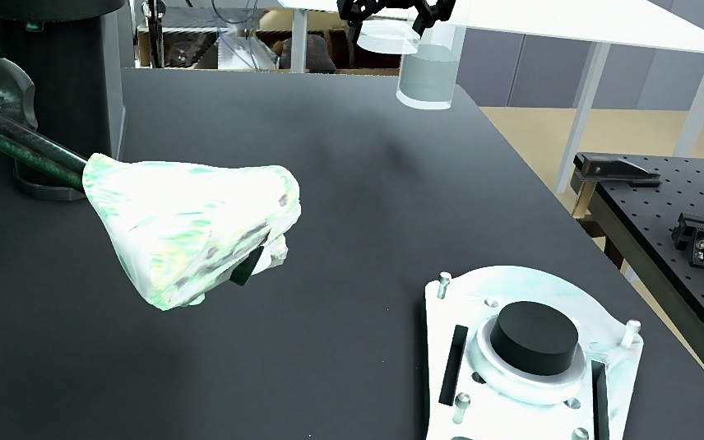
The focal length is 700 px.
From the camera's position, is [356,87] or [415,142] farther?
[356,87]

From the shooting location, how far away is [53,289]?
0.602m

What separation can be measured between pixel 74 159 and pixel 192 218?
9.8 cm

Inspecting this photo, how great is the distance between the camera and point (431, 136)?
0.967m

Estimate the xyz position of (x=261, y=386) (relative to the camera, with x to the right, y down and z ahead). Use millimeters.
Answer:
(-70, 129, 535)

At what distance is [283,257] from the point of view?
46.8 cm

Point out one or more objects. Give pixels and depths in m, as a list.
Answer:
- white cloth (169, 240): 0.375 m
- black round disc (544, 345): 0.519 m

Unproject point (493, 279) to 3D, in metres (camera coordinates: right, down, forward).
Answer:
(0.132, 0.055, 0.653)

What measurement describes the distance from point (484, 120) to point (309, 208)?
38.8 cm

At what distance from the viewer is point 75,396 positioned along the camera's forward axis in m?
0.505

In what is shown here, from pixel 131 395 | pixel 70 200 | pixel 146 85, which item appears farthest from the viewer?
pixel 146 85

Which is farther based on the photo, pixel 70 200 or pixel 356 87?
pixel 356 87

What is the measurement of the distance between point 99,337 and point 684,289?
1.839ft

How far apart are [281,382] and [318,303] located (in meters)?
0.104

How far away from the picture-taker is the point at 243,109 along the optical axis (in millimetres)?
976

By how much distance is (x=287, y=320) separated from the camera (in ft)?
1.983

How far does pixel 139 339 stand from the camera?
1.847 feet

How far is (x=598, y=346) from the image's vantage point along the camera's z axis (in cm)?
58.8
